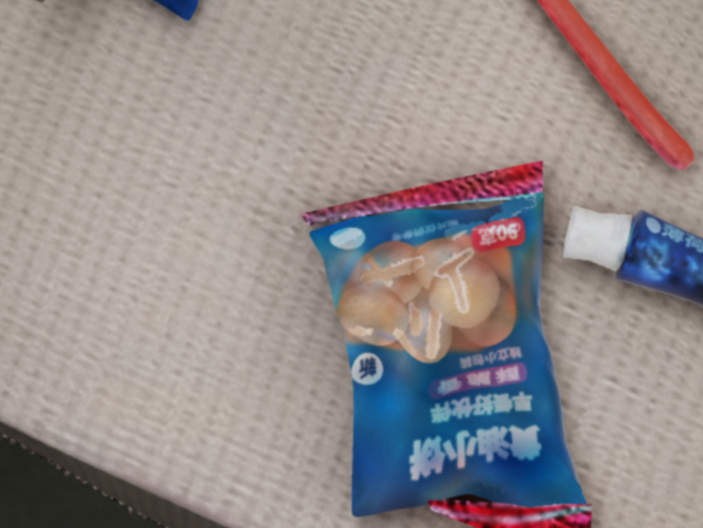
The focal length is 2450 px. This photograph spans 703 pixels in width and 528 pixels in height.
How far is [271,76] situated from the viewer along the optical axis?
1270 millimetres

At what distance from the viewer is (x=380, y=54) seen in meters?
1.273

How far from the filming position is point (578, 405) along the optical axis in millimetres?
1249

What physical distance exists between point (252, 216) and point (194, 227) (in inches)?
1.19

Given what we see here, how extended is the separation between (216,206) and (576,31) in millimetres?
207

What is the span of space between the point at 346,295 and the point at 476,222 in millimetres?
76

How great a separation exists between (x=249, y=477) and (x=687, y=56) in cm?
31.6

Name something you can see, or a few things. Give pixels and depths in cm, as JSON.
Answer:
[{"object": "red curved stick", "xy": [573, 23], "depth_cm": 126.3}, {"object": "blue snack bag", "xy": [453, 351], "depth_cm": 121.6}]

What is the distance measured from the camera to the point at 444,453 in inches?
47.44

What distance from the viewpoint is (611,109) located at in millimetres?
1271

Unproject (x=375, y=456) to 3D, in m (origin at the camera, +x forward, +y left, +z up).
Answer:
(1.207, -0.012, -0.095)

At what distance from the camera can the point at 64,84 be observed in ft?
4.159

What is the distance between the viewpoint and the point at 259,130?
49.83 inches

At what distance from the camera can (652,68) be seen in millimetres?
1275

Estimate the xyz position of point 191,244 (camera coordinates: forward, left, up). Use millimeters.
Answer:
(1256, 82, 10)
